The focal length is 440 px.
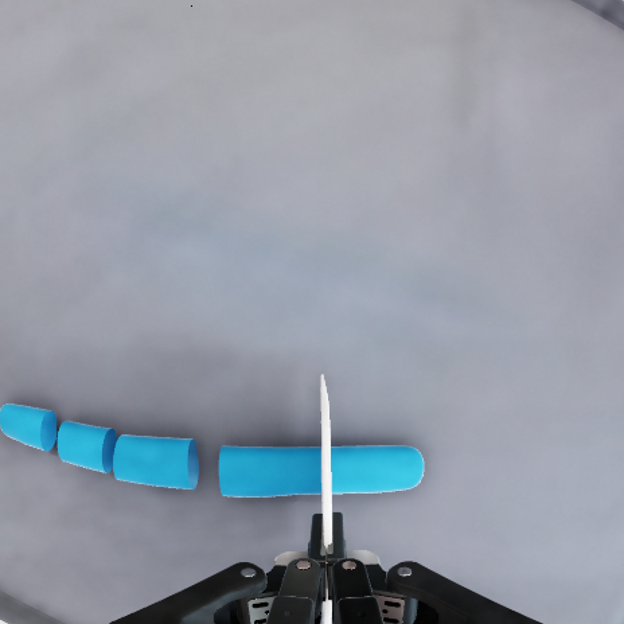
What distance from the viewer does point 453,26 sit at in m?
0.23

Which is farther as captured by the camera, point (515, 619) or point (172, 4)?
point (172, 4)

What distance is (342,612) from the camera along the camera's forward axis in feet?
0.34

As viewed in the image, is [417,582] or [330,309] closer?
[417,582]

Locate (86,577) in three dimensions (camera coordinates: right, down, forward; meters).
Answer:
(-0.176, 0.201, 0.263)

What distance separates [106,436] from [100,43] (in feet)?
0.83

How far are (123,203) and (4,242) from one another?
95 mm

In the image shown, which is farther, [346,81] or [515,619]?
[346,81]

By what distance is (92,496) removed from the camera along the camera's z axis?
257 mm

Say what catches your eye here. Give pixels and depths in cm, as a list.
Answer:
- white flat plate (324,479): 15.4 cm
- blue cylinder (396,467): 23.2 cm

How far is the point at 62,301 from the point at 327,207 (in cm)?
17.3

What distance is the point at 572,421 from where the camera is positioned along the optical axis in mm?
251

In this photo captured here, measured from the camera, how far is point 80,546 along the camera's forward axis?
26.0cm

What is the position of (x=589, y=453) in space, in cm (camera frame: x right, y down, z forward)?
(19.4, 9.9, 25.3)

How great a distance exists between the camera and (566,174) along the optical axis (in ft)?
0.78

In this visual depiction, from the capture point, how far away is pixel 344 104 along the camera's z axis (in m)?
0.24

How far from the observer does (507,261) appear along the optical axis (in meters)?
0.24

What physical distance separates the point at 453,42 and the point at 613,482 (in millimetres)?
328
